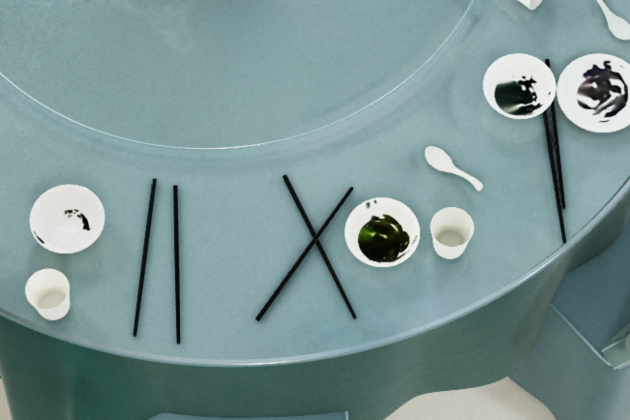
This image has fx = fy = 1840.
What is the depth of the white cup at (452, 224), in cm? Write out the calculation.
True span ~ 8.1 cm
Opposite edges: (438, 253), (461, 209)
Span in pixels = sqrt((461 - 438)**2 + (253 - 209)**2) = 50 px
Distance = focal length * true span / span in pixels = 1840 * 8.1 / 50 = 298.1 cm
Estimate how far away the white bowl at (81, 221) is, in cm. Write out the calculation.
True span ~ 11.6 cm
Opposite edges: (30, 219), (104, 219)
Span in pixels = 104 - 30 = 74 px
Distance = focal length * true span / span in pixels = 1840 * 11.6 / 74 = 288.4 cm
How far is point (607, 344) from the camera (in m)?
3.16
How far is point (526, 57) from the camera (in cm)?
298.6
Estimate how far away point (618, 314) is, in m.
3.20
